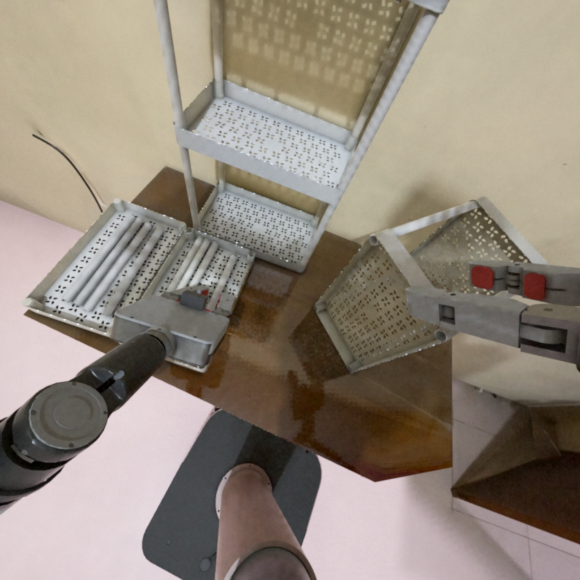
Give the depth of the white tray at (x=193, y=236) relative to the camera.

The z-distance from the camera to the white tray at (x=193, y=236) is 687 millimetres.

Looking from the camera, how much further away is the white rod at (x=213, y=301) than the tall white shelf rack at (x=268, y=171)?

Along the optical axis, the white rod at (x=213, y=301) is offset behind the tall white shelf rack at (x=268, y=171) by 152 millimetres.

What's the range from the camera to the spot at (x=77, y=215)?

Relative to the camera, the spot at (x=77, y=215) sits at a depth of 1270 millimetres.

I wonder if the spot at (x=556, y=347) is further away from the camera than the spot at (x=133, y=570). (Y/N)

N.

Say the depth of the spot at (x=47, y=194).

From the lens, the spot at (x=47, y=194) is about 1188 millimetres away.

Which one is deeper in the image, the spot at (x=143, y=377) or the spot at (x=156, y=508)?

Measured from the camera, the farther of the spot at (x=156, y=508) and the spot at (x=143, y=377) is the spot at (x=156, y=508).

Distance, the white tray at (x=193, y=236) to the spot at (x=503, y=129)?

The real-world distance between the white tray at (x=193, y=236) and the spot at (x=503, y=129) is approximately 706 millimetres.

